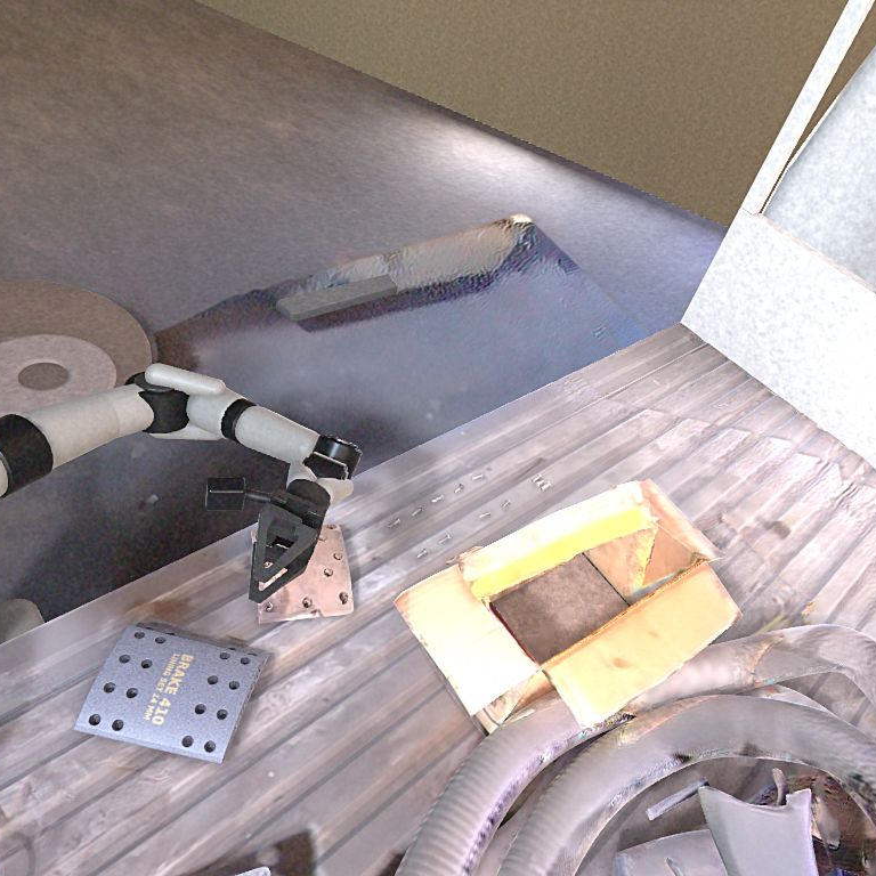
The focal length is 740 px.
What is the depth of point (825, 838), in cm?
119.8
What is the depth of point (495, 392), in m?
2.750
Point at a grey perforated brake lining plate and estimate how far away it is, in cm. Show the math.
Pixel: (189, 663)
Edges: (97, 676), (241, 712)
Size in the image = √((241 - 97)² + (712 - 676)²) = 148 px
Actual size ≈ 20.0 cm
Distance from the camera = focal length · actual size / size in the image = 740 · 20.0 / 148 = 100.0 cm
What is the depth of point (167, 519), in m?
1.995
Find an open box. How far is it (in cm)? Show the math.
Pixel: (472, 618)
Edges: (523, 527), (637, 697)
Size in the image = √((637 - 523)² + (697 - 527)²) = 205 px
Actual size ≈ 30.4 cm
Distance from the camera = focal length · actual size / size in the image = 740 · 30.4 / 205 = 109.7 cm
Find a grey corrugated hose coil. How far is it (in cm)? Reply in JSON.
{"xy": [699, 718], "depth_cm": 109.9}
